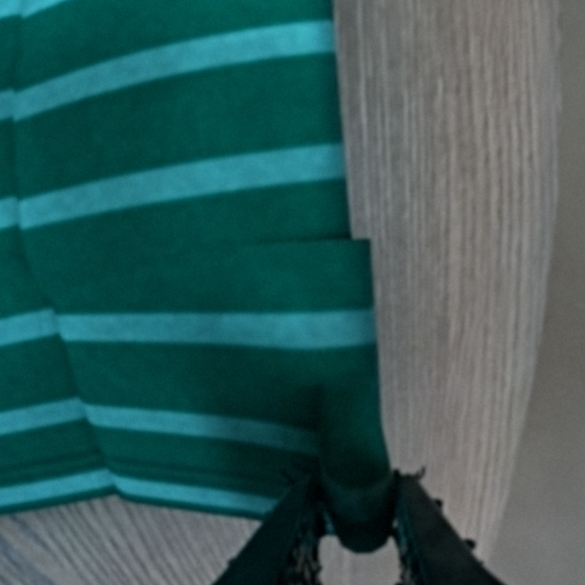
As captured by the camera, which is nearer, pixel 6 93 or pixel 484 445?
pixel 6 93

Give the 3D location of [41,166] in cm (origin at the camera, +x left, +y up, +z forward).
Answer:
(6.0, 2.8, 8.8)

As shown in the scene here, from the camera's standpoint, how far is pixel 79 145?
0.282 feet

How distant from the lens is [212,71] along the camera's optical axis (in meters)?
0.079

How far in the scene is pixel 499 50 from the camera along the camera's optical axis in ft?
0.459

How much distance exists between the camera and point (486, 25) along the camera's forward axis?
13.4 cm

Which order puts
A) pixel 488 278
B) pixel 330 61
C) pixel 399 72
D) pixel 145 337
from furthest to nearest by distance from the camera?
pixel 488 278
pixel 399 72
pixel 145 337
pixel 330 61

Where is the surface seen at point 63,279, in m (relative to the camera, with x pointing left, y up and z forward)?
(0.056, 0.003, 0.096)

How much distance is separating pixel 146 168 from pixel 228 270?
0.028 meters

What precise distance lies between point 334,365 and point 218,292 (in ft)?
0.091

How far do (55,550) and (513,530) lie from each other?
0.291m

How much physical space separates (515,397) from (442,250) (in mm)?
116

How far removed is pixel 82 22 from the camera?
7.8 centimetres

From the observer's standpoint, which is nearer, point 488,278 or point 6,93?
point 6,93

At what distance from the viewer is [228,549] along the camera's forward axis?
162 mm

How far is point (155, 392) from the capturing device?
10.2 centimetres

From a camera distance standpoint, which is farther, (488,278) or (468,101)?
(488,278)

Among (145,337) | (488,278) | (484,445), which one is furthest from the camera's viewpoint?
(484,445)

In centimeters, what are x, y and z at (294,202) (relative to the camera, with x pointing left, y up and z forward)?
(0.0, 1.8, 8.4)

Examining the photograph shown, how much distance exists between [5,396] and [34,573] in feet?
0.287

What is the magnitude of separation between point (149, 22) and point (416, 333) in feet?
0.464

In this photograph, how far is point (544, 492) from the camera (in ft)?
0.730

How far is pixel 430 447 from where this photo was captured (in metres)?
0.195
